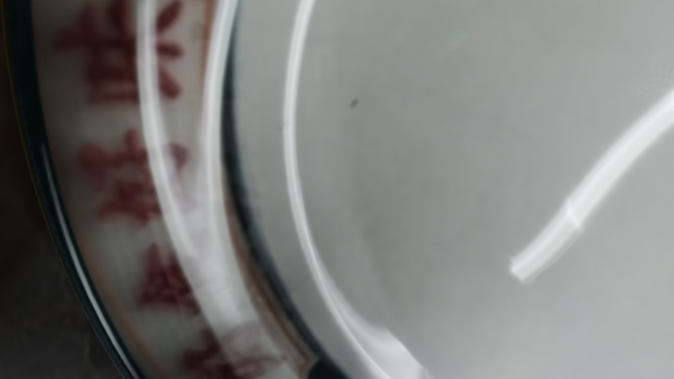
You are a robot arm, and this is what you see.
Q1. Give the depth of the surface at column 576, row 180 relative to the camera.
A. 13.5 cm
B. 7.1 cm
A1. B.

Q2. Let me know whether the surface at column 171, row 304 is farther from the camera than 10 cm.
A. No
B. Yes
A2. A.

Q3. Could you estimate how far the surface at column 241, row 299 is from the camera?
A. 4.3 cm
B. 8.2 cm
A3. B.

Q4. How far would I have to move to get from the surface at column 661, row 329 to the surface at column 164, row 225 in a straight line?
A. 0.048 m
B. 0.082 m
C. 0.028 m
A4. B.

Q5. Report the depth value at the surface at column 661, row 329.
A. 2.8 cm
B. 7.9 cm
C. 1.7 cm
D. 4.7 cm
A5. B.

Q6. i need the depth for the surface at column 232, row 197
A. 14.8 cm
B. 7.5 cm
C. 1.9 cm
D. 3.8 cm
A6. B.

